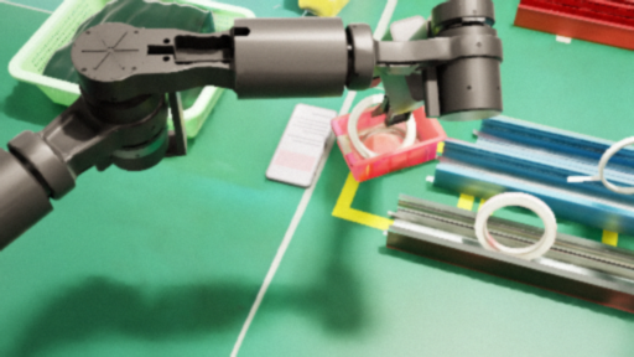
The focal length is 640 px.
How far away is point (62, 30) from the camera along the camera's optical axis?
42.58 inches

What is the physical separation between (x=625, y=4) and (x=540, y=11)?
0.153 meters

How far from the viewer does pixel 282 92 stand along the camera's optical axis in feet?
1.828

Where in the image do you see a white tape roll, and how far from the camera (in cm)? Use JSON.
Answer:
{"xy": [357, 114], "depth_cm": 95.7}

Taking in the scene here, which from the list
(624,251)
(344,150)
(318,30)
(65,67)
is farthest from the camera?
(65,67)

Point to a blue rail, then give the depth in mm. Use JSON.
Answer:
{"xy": [538, 140], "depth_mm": 969}

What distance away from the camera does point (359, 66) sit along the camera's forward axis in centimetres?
55.3

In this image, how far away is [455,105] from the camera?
56.6 cm

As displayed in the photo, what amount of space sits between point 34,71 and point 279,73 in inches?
26.01

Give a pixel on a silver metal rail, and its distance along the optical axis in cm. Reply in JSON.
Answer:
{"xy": [571, 274], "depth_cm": 80.2}

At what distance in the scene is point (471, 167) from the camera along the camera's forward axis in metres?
0.959

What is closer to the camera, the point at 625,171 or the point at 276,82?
the point at 276,82

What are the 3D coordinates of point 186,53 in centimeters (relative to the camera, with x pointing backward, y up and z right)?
(-57.1, 11.1, -11.6)

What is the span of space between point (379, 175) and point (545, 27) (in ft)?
1.413

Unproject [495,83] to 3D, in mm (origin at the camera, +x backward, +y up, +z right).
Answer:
(-568, 84, 159)

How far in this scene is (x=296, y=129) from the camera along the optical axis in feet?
3.307

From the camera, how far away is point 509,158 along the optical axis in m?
0.924

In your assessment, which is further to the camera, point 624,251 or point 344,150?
point 344,150

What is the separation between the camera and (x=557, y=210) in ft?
2.921

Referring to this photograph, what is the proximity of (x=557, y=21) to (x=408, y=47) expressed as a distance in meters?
0.643

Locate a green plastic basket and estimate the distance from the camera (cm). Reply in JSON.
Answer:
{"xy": [29, 74], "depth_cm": 99.1}
